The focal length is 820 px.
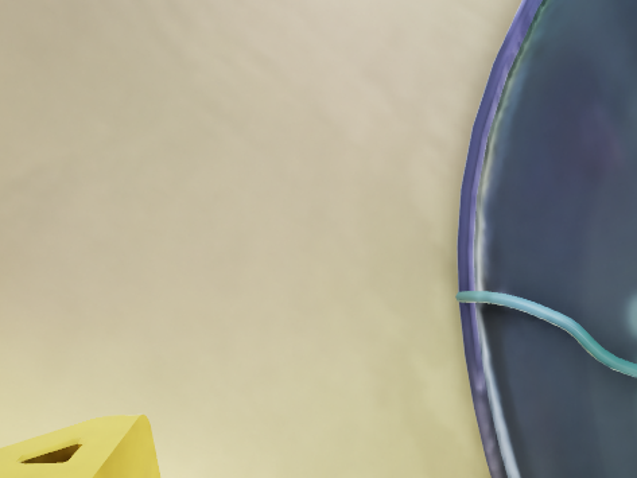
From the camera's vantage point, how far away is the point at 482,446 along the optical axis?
0.23 m

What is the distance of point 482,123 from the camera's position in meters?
0.21

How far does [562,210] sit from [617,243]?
0.01m

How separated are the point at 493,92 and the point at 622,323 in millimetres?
68

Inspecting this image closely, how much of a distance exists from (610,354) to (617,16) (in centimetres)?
7.9

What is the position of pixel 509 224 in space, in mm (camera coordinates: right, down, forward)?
(48, -4, 203)

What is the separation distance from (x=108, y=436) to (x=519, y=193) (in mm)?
137

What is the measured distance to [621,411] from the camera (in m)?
0.19

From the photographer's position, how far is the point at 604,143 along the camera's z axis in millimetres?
184

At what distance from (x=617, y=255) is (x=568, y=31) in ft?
0.18

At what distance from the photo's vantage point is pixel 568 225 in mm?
189

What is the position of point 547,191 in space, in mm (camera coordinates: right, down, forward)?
(55, -11, 194)

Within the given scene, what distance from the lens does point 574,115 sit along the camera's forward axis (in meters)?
0.19

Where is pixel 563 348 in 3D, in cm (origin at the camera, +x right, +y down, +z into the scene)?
(5.9, 2.6, 19.4)

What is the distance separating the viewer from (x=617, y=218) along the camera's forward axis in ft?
0.60

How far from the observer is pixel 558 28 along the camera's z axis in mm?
199

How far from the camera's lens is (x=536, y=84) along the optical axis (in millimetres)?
200
